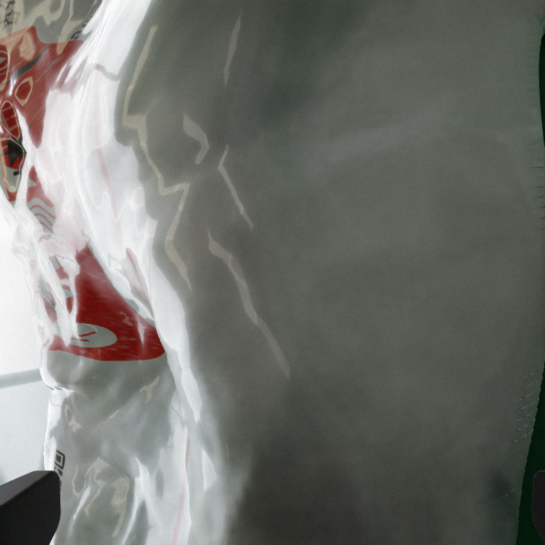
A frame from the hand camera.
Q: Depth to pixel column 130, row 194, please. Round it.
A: 8 cm.
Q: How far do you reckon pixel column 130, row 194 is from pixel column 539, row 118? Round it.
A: I'd say 10 cm.
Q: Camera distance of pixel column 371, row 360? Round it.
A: That's 8 cm.
